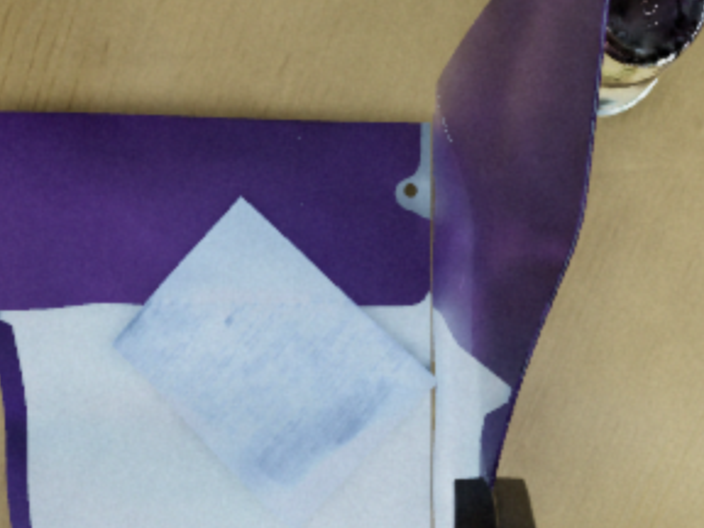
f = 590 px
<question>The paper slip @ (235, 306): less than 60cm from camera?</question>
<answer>yes</answer>
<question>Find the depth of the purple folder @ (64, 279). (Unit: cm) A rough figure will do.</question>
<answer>~35cm</answer>
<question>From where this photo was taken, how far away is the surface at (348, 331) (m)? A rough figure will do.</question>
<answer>~0.34m</answer>
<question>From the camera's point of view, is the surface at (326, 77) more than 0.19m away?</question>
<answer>yes</answer>
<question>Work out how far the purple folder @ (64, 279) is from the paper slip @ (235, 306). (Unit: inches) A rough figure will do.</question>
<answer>~3in</answer>
